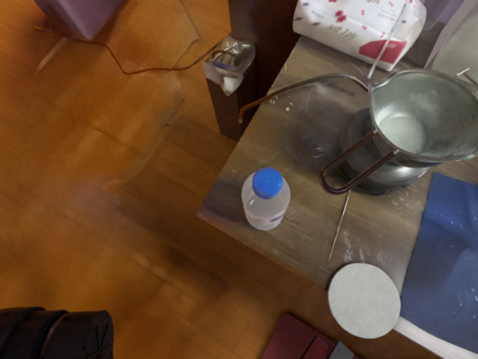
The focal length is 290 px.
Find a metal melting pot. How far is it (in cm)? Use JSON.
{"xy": [401, 116], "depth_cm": 41.3}
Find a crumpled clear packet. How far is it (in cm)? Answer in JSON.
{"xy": [229, 70], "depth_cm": 82.8}
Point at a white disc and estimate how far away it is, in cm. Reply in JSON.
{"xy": [365, 308], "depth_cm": 40.9}
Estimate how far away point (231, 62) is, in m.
0.914
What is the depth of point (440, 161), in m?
0.328
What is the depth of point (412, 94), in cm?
39.4
